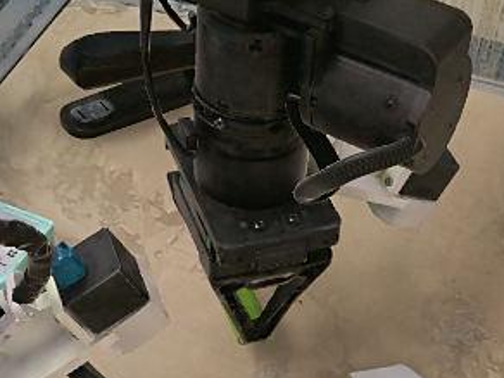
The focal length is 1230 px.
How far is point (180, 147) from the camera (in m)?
0.607
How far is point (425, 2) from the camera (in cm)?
53.6
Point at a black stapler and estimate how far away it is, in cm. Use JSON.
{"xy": [97, 56], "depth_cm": 80.4}
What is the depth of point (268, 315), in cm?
67.0
